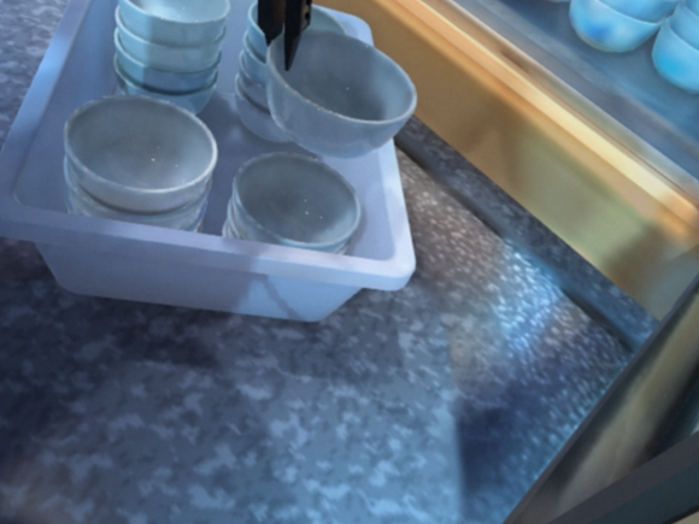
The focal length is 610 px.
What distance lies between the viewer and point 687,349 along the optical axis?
0.40 m

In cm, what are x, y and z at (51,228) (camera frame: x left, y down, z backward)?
(20.1, -2.3, -40.8)

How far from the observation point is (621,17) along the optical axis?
0.69 meters

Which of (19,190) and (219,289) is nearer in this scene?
(19,190)

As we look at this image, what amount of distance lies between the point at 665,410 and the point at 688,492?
226 millimetres

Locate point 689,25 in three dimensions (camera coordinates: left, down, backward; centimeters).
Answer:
(-38.3, -26.6, -69.1)

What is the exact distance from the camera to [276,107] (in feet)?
1.38

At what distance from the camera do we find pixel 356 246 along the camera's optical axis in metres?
0.57

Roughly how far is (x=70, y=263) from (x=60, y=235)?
65mm

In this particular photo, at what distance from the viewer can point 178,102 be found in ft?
2.14

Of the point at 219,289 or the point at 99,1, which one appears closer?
the point at 219,289

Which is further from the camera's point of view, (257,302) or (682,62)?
(682,62)

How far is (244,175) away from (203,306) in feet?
0.40

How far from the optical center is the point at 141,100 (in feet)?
1.63

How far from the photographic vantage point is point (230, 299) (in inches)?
20.89

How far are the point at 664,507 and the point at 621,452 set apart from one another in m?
0.18

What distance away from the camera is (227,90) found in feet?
2.50

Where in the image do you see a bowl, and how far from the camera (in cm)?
(373, 94), 48.4 cm
